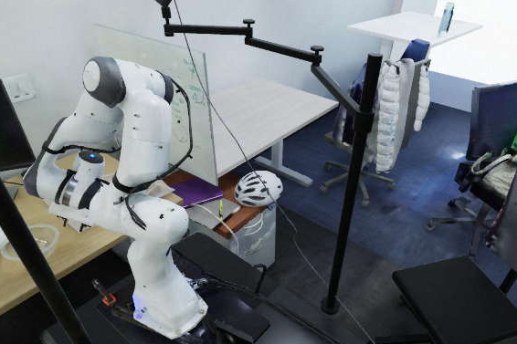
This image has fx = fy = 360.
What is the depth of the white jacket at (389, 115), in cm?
221.0
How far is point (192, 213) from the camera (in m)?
1.747
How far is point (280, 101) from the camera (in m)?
2.461
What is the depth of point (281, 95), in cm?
255.2
